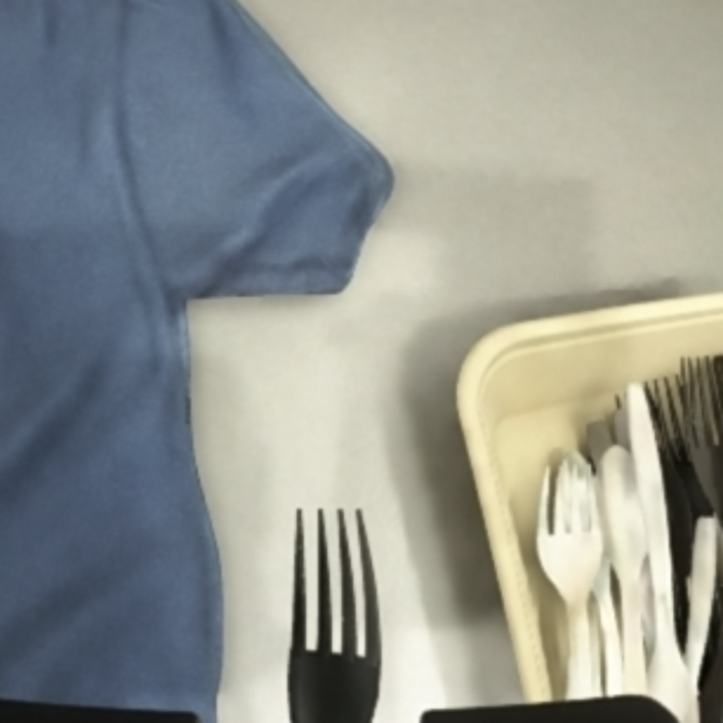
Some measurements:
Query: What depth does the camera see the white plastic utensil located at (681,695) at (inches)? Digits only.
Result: 8
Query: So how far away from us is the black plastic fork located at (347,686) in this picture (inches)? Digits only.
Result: 5
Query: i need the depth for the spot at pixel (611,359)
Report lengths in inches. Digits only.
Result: 10
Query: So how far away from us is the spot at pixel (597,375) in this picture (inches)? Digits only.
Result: 10
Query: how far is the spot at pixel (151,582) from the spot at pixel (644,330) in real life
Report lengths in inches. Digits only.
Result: 8
